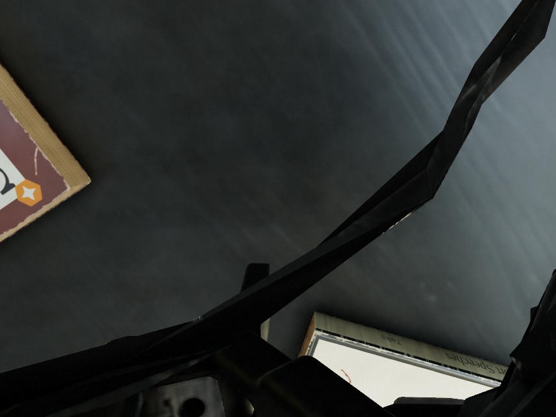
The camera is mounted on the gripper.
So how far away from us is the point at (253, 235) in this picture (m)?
0.207 metres

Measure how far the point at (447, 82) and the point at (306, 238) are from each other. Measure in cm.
8.1 centimetres

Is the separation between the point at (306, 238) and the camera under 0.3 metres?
yes

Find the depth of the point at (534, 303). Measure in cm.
20.9 centimetres

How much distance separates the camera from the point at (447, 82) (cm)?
18.1 centimetres

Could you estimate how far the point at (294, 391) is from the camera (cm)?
8.7 centimetres

